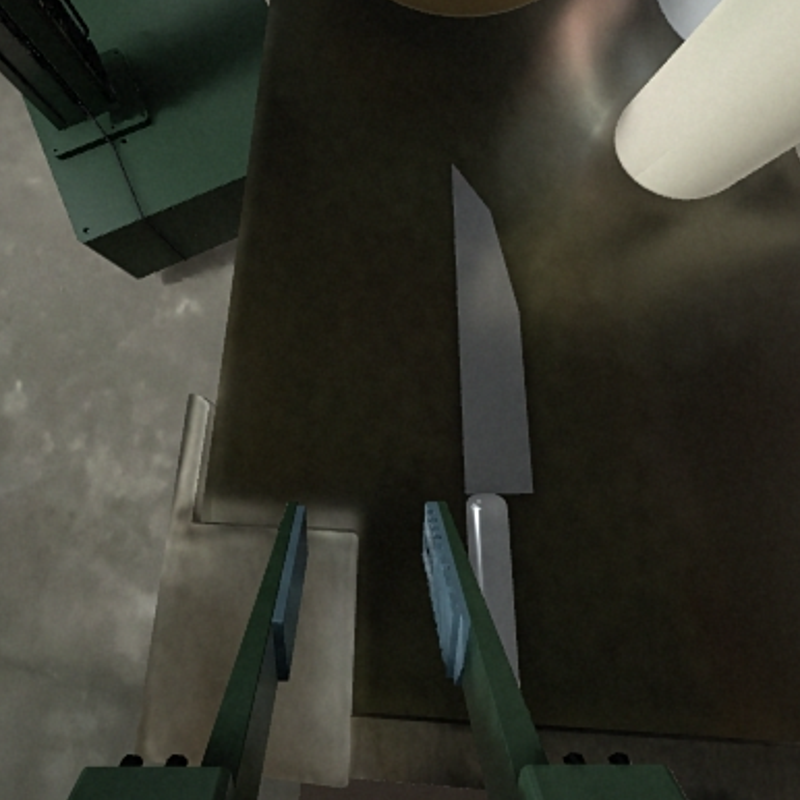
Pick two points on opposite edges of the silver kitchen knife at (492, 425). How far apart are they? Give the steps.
True size ≈ 3.4 cm
Edges: (462, 426), (528, 424)
Apparent size = √((528 - 462)² + (426 - 424)²) = 66 px
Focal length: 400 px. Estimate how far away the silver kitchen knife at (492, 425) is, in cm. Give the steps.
Depth = focal length · true size / apparent size = 400 · 3.4 / 66 = 20.6 cm
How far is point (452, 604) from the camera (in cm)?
10.7
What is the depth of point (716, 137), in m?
0.186
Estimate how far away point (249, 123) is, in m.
0.769
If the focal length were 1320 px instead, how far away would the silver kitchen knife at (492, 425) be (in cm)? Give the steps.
Depth = focal length · true size / apparent size = 1320 · 3.4 / 66 = 68.0 cm
